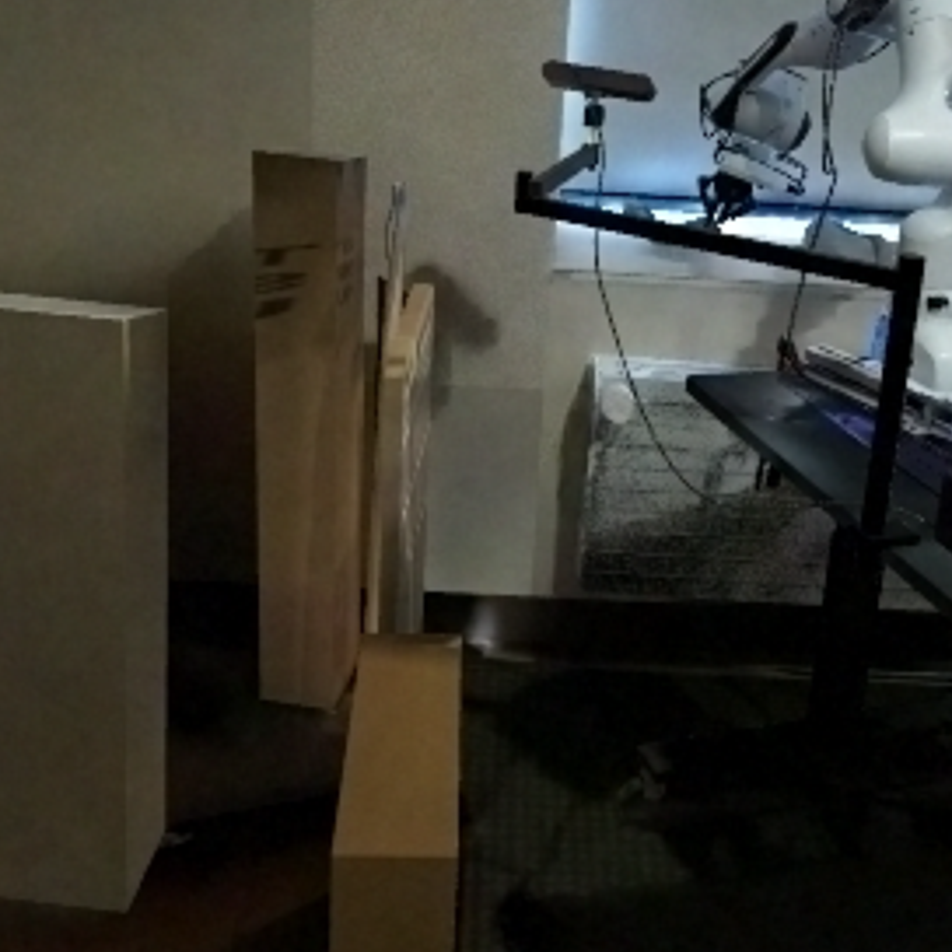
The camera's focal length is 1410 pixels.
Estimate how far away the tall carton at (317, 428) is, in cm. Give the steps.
Real size ≈ 19.8 cm
Edge pixels: (255, 428), (364, 428)
Size in the image = 364 - 255 = 109 px
Distance from the camera = focal length × real size / size in the image = 1410 × 19.8 / 109 = 256.1 cm
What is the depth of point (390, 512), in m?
2.211
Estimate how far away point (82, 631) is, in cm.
189.1
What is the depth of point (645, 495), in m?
2.618
